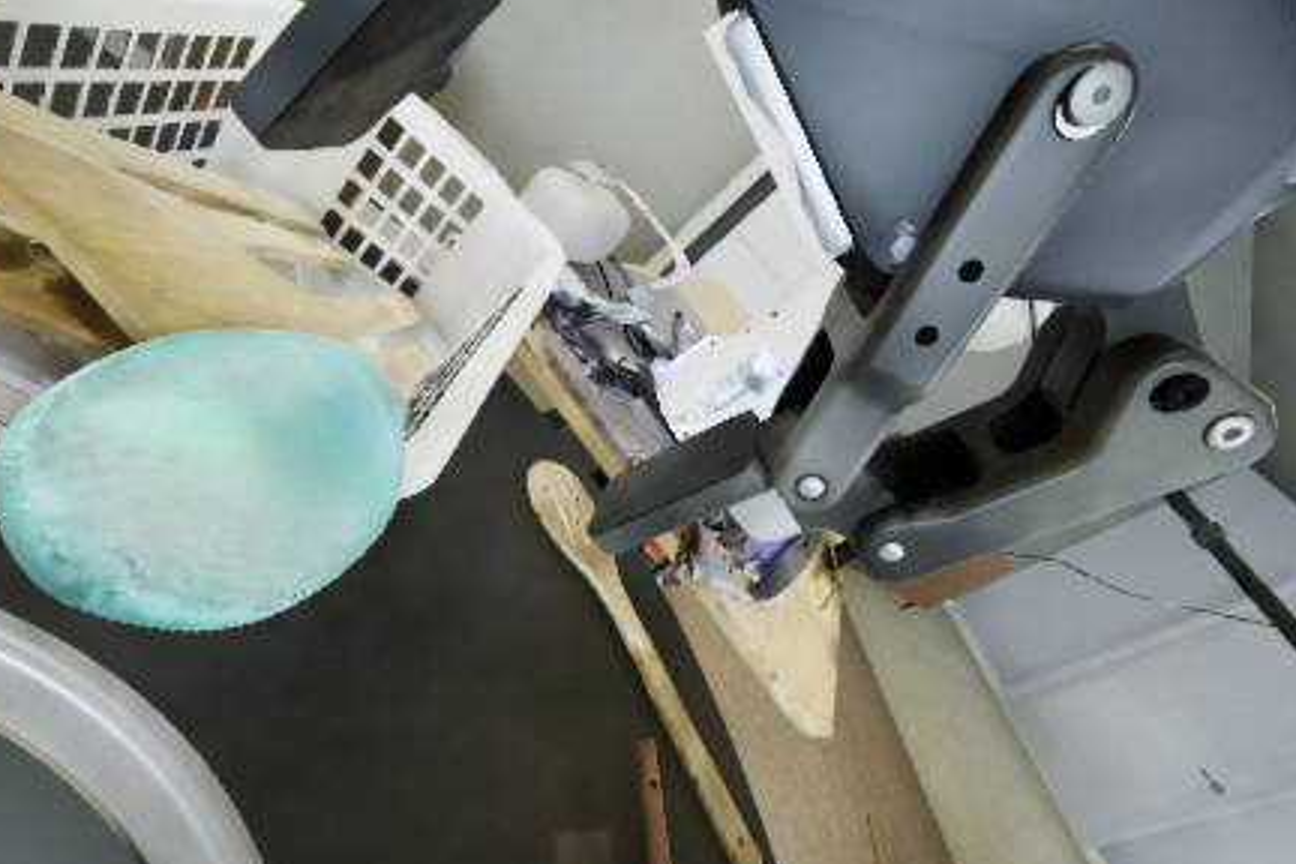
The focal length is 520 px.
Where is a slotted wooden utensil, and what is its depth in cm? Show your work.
Pixel: (667, 703)
Endpoints: (539, 462), (761, 862)
Apparent size = √((761 − 539)² + (862 − 462)²) = 457 px
Real size ≈ 30.2 cm
Depth = focal length × real size / apparent size = 520 × 30.2 / 457 = 34.4 cm
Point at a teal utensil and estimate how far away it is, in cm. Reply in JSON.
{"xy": [121, 502], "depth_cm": 8.0}
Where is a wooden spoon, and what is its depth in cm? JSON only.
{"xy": [661, 862], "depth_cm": 24.9}
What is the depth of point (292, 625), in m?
0.217
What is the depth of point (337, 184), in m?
0.340
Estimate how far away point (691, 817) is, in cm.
31.4
